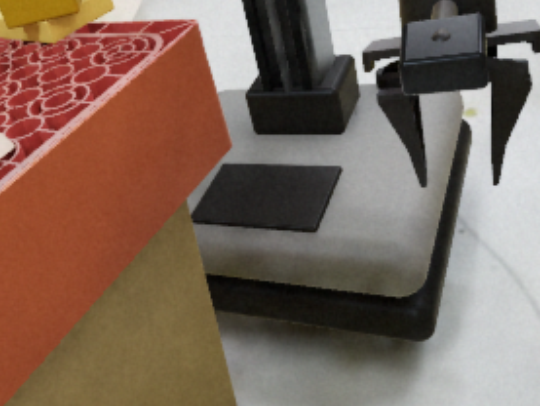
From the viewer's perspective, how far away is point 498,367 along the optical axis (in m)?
0.98

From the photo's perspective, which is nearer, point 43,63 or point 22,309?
point 22,309

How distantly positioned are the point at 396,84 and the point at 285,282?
549mm

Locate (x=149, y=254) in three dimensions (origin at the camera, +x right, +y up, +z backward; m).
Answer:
(-0.099, -0.042, -0.541)

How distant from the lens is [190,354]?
618 millimetres

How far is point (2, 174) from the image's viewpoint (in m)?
0.38

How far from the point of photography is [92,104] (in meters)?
0.42

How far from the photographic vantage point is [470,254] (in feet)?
3.78

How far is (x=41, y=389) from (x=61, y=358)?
0.03 meters

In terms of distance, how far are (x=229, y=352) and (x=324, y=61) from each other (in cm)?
49.0

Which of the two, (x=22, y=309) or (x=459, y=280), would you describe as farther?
(x=459, y=280)

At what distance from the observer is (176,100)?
489 millimetres

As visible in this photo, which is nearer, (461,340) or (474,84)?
(474,84)

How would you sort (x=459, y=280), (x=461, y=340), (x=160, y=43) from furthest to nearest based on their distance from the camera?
(x=459, y=280) > (x=461, y=340) > (x=160, y=43)

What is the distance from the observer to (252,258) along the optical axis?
3.162ft

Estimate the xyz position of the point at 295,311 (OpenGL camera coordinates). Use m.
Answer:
(0.032, -0.154, -0.990)

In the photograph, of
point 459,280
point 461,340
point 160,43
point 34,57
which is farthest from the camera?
point 459,280

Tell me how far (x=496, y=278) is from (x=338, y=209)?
29.5 centimetres

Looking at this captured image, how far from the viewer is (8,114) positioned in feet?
1.46

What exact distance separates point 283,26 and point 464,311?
0.50 meters

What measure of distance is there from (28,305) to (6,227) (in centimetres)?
5.4

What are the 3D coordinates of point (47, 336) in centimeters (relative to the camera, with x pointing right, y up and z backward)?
(-14.0, -8.5, -40.9)

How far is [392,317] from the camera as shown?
3.068ft
